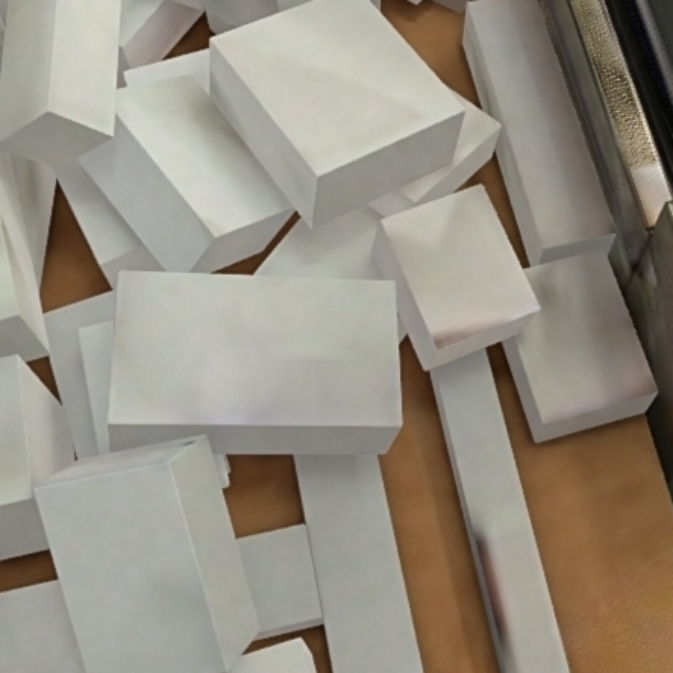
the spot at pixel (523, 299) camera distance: 68.3 centimetres.
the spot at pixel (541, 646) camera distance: 68.0 centimetres.
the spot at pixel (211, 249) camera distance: 69.2 centimetres.
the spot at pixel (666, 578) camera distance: 71.9 centimetres.
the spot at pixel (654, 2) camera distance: 73.5 centimetres.
